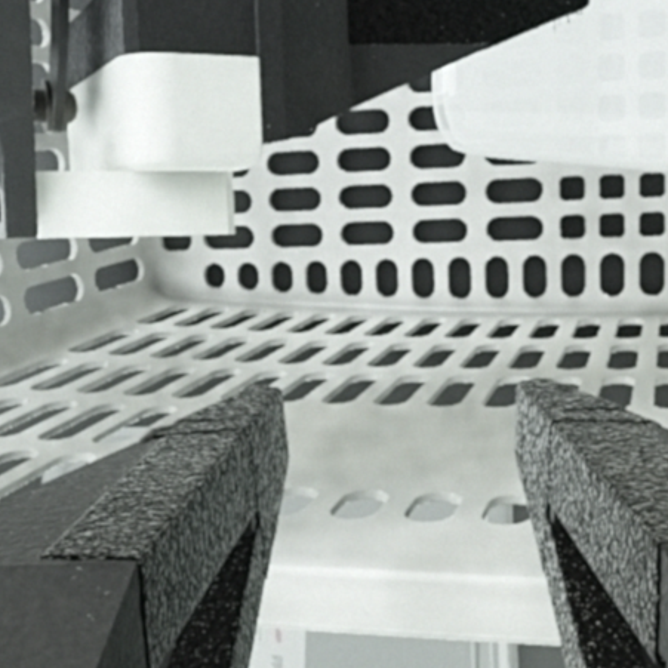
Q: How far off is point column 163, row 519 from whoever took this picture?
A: 11.2 cm.
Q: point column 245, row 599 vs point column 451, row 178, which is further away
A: I think point column 451, row 178.
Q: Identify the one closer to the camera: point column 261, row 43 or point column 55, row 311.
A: Point column 261, row 43 is closer to the camera.
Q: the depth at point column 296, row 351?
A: 39.0 cm or so.
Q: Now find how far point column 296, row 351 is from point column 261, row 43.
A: 21.8 cm
